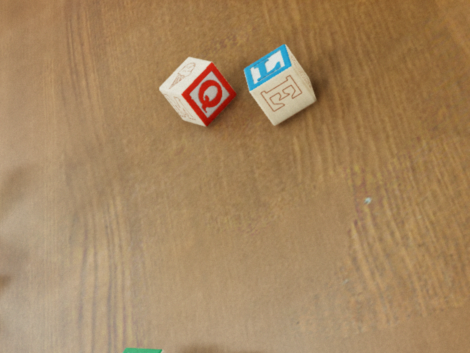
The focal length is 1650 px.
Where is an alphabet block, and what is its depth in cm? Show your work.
Position in the image: (206, 89)
Edge pixels: (176, 69), (219, 113)
Apparent span = sqrt((219 - 176)^2 + (113 - 69)^2) = 62 px
Physical span: about 4.1 cm
Depth = focal length * physical span / apparent span = 1650 * 4.1 / 62 = 109.1 cm
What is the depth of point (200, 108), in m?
1.04
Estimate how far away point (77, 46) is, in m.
1.27
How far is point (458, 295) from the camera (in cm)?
78.6
